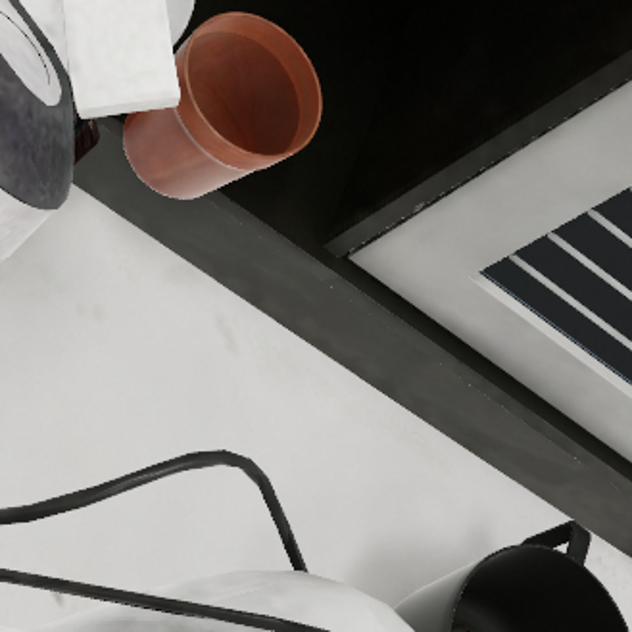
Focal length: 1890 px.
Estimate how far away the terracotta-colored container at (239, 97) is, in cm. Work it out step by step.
Actual size ≈ 10.2 cm
Edge pixels: (150, 187), (295, 42)
Size in pixels = √((295 - 150)² + (187 - 42)²) = 205 px
Depth = focal length · actual size / size in pixels = 1890 · 10.2 / 205 = 94.0 cm
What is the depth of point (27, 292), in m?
0.960
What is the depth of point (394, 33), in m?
1.077
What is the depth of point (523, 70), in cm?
89.6
